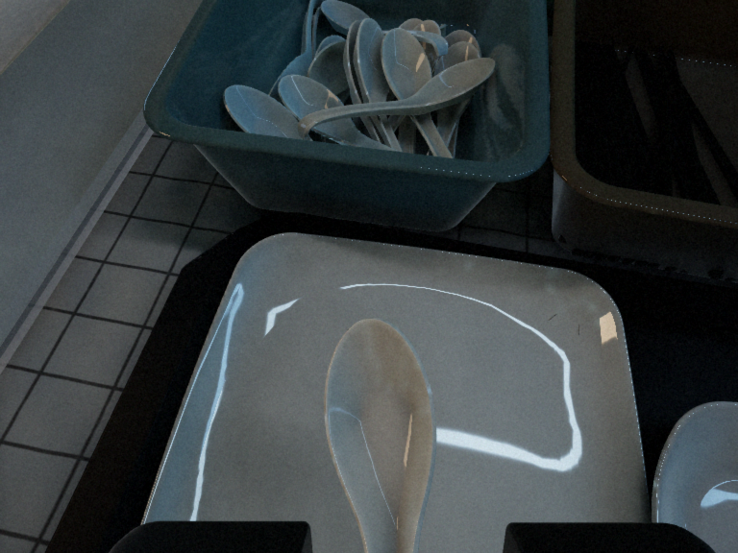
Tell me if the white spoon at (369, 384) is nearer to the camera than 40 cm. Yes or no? Yes
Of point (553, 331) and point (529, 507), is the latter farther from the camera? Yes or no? No
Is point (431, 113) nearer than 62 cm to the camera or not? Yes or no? Yes
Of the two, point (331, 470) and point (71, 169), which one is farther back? point (71, 169)
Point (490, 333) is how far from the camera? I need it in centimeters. 27.6
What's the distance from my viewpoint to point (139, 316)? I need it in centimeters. 29.4
